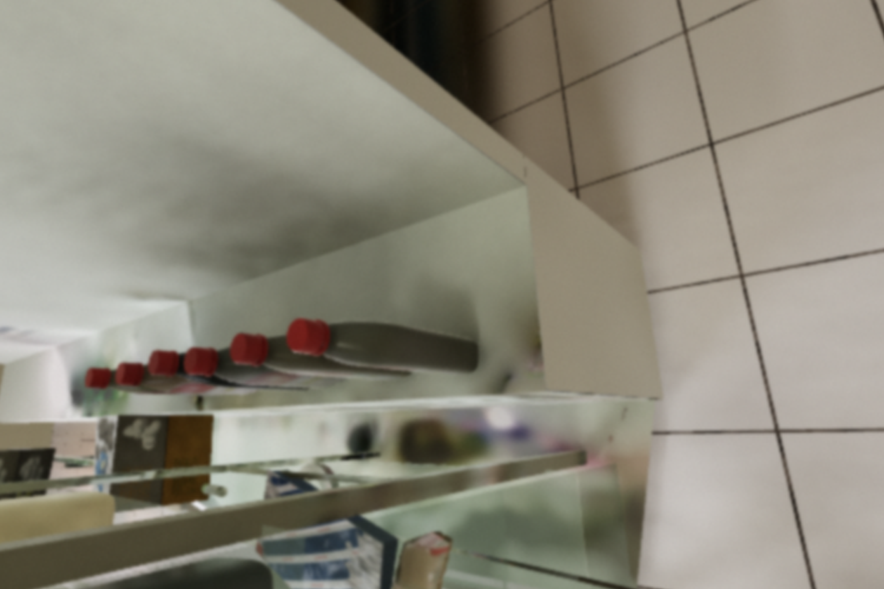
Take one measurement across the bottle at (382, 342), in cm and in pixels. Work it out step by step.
Actual size ≈ 5.5 cm
Edges: (380, 368), (385, 321)
Size in the image = √((385 − 380)² + (368 − 321)²) = 47 px
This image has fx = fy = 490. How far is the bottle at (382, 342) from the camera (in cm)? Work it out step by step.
Distance = focal length × actual size / size in the image = 490 × 5.5 / 47 = 57.3 cm
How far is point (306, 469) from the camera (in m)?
1.349
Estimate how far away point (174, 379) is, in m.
0.873
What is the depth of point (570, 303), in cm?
75.4
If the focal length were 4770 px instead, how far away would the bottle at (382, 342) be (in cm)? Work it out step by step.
Distance = focal length × actual size / size in the image = 4770 × 5.5 / 47 = 558.2 cm
